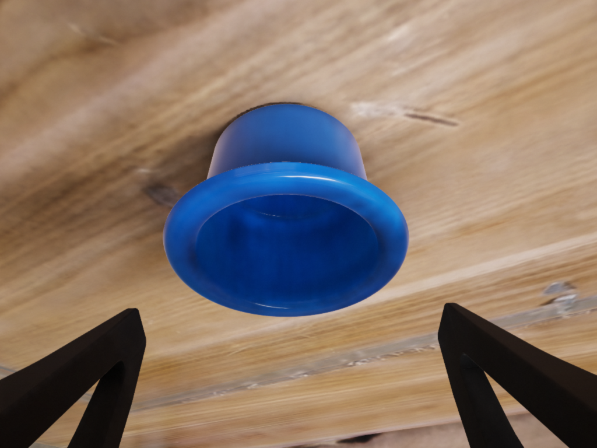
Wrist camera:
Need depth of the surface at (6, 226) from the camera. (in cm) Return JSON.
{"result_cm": 18.0}
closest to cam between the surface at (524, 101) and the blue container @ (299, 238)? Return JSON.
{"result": "surface at (524, 101)"}
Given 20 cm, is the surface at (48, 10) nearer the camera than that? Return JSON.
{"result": true}
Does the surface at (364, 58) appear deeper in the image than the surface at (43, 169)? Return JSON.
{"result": false}
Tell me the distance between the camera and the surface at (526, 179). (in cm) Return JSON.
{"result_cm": 16.3}
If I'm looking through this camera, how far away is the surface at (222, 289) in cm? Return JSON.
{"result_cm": 13.6}
